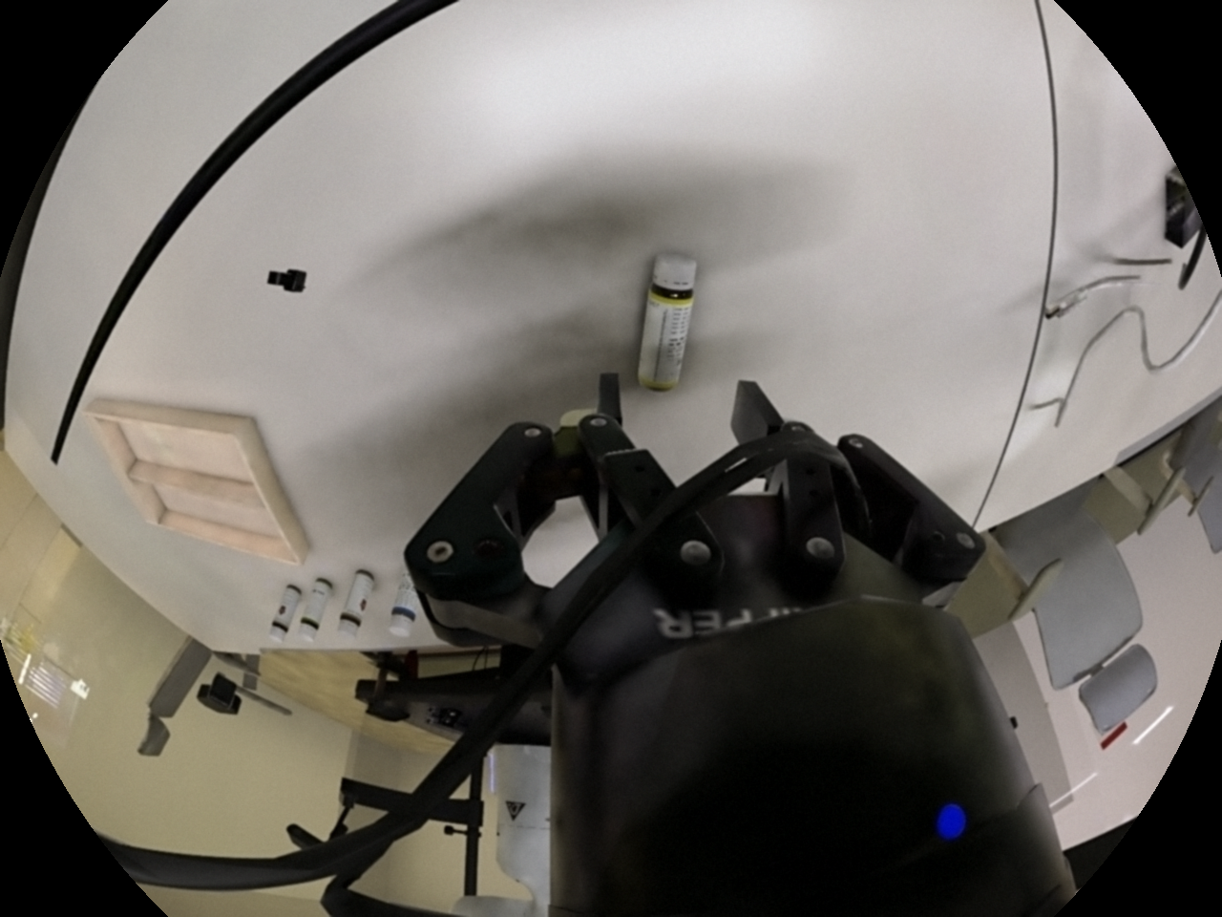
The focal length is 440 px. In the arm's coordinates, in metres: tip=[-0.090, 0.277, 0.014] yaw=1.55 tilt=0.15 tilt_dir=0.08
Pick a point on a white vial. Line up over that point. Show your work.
White vial: at (667, 327)
Spot straight below the gripper: (655, 319)
Offset right in the picture ≈ 0.007 m
Offset up in the picture ≈ -0.003 m
Picture right, in the arm's axes = (cos(yaw), sin(yaw)) = (cos(1.55), sin(1.55)) = (0.021, 1.000)
Picture up, in the arm's axes = (-sin(yaw), cos(yaw)) = (-1.000, 0.021)
Move = offset right × picture right + offset up × picture up = 0.007 × (0.021, 1.000) + (-0.003) × (-1.000, 0.021) = (0.003, 0.007) m
Target = tip + move = (-0.090, 0.277) + (0.003, 0.007) = (-0.087, 0.284) m
Length of the move = √(0.003² + 0.007²) = 0.008 m
Already lined up (within 0.02 m)? 0.008 < 0.02, so yes
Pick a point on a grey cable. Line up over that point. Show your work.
Grey cable: at (1087, 350)
Spot straight below the gripper: (655, 319)
Offset right in the picture ≈ 0.358 m
Offset up in the picture ≈ 0.044 m (measured in the arm's xy plane; from this camera angle, the point appears below the landing spot)
Picture right, in the arm's axes = (cos(yaw), sin(yaw)) = (cos(1.55), sin(1.55)) = (0.021, 1.000)
Picture up, in the arm's axes = (-sin(yaw), cos(yaw)) = (-1.000, 0.021)
Move = offset right × picture right + offset up × picture up = 0.358 × (0.021, 1.000) + 0.044 × (-1.000, 0.021) = (-0.036, 0.359) m
Target = tip + move = (-0.090, 0.277) + (-0.036, 0.359) = (-0.126, 0.636) m
Length of the move = √((-0.036)² + 0.359²) = 0.361 m
Already lined up (within 0.02 m)? 0.361 ≥ 0.02, so no
